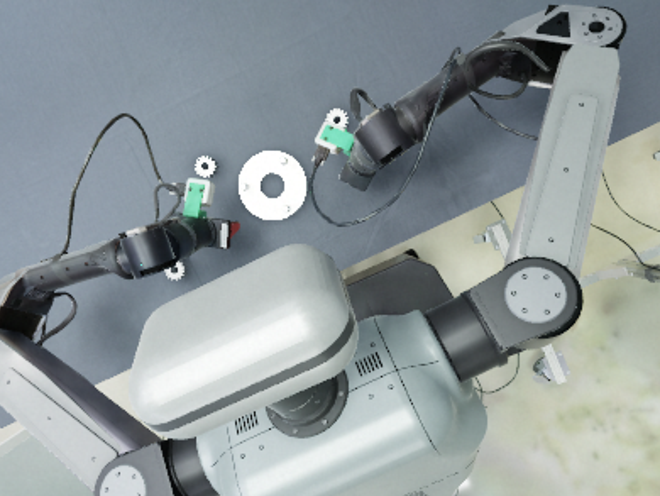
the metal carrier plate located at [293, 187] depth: 37.9 inches
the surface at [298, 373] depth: 13.0 inches
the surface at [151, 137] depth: 38.4 inches
